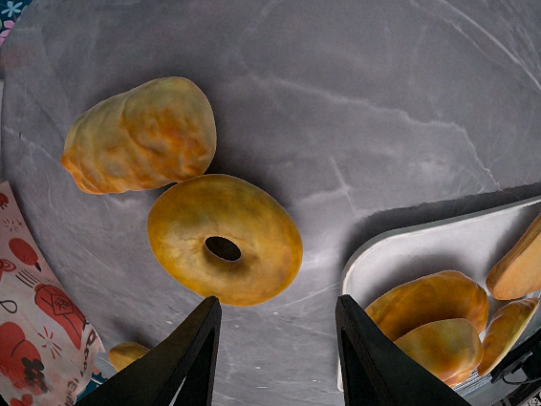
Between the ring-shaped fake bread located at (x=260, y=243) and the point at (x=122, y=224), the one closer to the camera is the ring-shaped fake bread located at (x=260, y=243).
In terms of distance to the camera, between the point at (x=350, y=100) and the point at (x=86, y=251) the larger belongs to the point at (x=86, y=251).
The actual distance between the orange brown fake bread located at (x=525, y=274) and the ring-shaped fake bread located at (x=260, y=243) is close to 24 cm.
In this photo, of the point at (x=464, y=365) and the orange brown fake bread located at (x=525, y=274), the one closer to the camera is the point at (x=464, y=365).
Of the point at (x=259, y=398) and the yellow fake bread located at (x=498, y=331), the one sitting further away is the point at (x=259, y=398).
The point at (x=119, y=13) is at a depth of 10 cm.
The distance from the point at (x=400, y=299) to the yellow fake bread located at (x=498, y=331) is 16 cm.
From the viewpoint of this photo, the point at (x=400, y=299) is 13 cm away.
